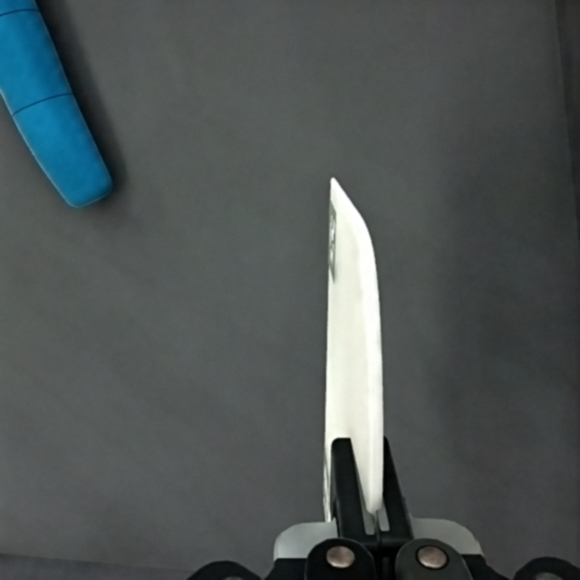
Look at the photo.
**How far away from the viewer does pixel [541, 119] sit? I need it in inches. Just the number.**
8.2

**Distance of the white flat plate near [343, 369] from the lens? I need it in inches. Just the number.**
6.3

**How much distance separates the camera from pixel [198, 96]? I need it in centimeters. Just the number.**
24.5

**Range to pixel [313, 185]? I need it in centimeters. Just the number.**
24.2

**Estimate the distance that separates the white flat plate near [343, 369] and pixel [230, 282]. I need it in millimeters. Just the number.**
119

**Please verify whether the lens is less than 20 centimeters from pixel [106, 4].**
no

